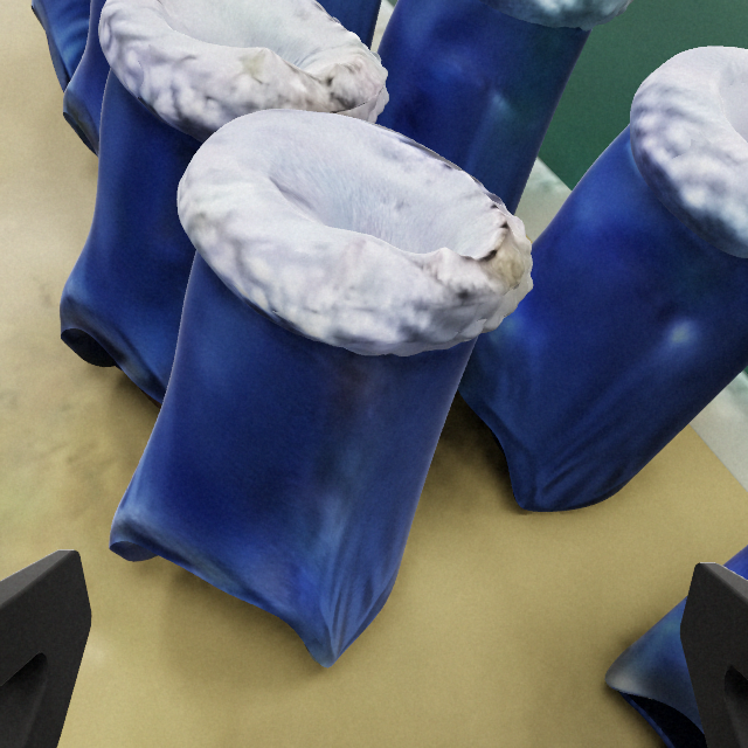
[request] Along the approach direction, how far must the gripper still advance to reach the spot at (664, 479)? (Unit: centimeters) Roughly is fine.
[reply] Around 18 cm
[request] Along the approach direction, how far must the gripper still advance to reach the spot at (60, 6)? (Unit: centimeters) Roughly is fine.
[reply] Around 35 cm
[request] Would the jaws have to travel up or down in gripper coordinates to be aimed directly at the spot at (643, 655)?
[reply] Down
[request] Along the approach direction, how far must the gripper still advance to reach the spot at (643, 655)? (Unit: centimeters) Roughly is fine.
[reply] Around 9 cm
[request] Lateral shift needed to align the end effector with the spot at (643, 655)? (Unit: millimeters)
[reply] Right by 81 mm
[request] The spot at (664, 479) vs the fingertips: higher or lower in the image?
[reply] Higher
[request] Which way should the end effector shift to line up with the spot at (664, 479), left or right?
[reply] Right
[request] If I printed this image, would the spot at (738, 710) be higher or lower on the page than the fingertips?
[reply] Lower
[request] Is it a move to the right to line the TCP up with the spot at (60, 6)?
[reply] No
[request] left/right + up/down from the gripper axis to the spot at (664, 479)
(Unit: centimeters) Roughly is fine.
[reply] Right by 11 cm; down by 10 cm
